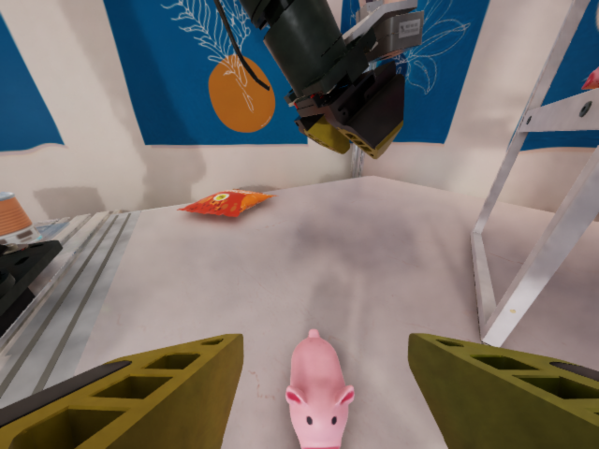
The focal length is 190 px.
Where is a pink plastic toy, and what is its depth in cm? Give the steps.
Pixel: (314, 383)
Edge pixels: (286, 389), (353, 389)
Size in the image = 353 − 286 = 67 px
True size ≈ 3.3 cm
Distance from the camera = focal length × true size / size in the image = 190 × 3.3 / 67 = 9.4 cm
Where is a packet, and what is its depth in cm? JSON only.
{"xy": [237, 198], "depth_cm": 37.1}
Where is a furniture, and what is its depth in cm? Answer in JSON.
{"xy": [564, 239], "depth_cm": 10.0}
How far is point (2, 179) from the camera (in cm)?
33.2
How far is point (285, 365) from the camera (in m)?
0.130
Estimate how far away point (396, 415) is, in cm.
10.6
